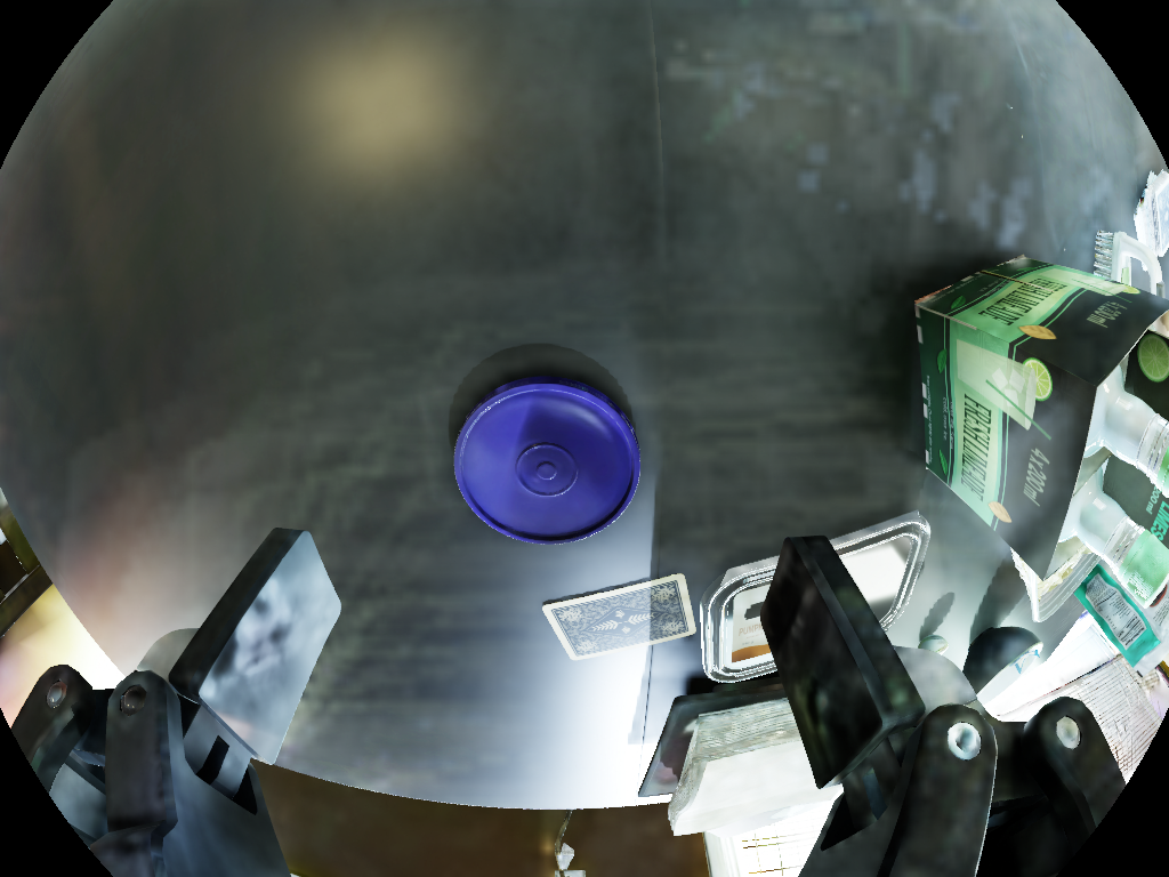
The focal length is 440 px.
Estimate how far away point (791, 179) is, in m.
0.15
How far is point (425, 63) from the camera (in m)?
0.13
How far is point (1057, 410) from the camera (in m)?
0.10
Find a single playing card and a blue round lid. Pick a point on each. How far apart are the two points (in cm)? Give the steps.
Single playing card: pixel (668, 602), depth ≈ 25.8 cm
Blue round lid: pixel (565, 434), depth ≈ 19.9 cm
Difference in the image plane ≈ 11.9 cm
Depth difference = 25.8 - 19.9 = 5.9 cm
Total distance = √(difference in the image plane² + depth difference²) = √(11.9² + 5.9²) = 13.3 cm
